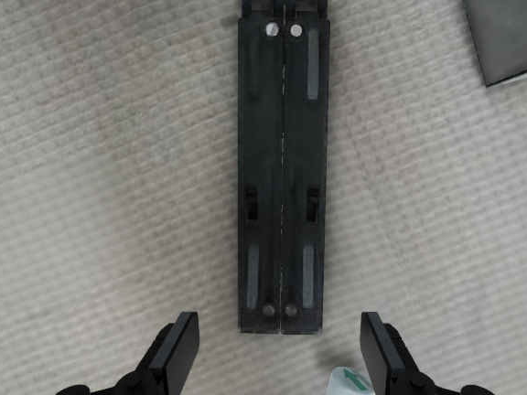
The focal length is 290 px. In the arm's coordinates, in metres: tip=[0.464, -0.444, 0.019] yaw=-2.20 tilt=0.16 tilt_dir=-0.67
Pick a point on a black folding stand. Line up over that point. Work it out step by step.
Black folding stand: at (305, 91)
Going straight down, the gripper lands at: (281, 283)
Error right in the image ≈ 0.016 m
Error up in the image ≈ 0.131 m
Image right, in the arm's axes = (cos(yaw), sin(yaw)) = (cos(-2.20), sin(-2.20)) = (-0.589, -0.808)
Image up, in the arm's axes = (-sin(yaw), cos(yaw)) = (0.808, -0.589)
Move = error right · image right + error up · image up = 0.016 · (-0.589, -0.808) + 0.131 · (0.808, -0.589) = (0.096, -0.090) m
Target = tip + move = (0.464, -0.444) + (0.096, -0.090) = (0.560, -0.534) m
Distance to move = √(0.096² + (-0.090)²) = 0.132 m
Lined up already (within 0.02 m)? 0.132 ≥ 0.02, so no
